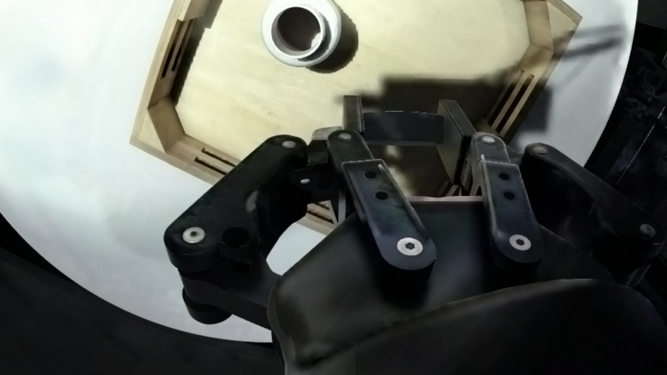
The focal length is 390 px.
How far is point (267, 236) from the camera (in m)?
0.110
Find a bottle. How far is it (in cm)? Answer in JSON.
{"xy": [314, 18], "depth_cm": 32.0}
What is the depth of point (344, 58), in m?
0.336
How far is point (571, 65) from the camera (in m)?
0.344
